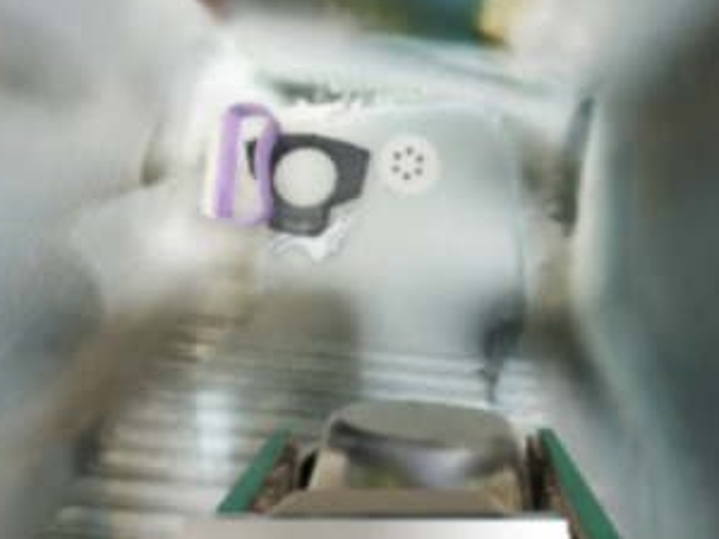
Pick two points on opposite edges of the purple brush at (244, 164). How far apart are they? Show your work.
Real size ≈ 4.8 cm
Edges: (208, 161), (268, 166)
Apparent size = √((268 − 208)² + (166 − 161)²) = 60 px
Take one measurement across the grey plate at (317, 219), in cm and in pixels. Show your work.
Real size ≈ 8.4 cm
Edges: (310, 234), (322, 136)
Apparent size = √((322 − 310)² + (234 − 136)²) = 99 px
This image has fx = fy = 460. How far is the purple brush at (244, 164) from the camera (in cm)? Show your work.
Depth = focal length × real size / apparent size = 460 × 4.8 / 60 = 36.8 cm
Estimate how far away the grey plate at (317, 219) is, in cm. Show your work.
Depth = focal length × real size / apparent size = 460 × 8.4 / 99 = 39.0 cm
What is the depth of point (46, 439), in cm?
25.4
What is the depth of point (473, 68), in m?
0.40
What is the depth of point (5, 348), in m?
0.26
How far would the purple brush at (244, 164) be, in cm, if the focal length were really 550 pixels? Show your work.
Depth = focal length × real size / apparent size = 550 × 4.8 / 60 = 44.0 cm
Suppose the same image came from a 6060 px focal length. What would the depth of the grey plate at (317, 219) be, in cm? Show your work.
Depth = focal length × real size / apparent size = 6060 × 8.4 / 99 = 514.2 cm
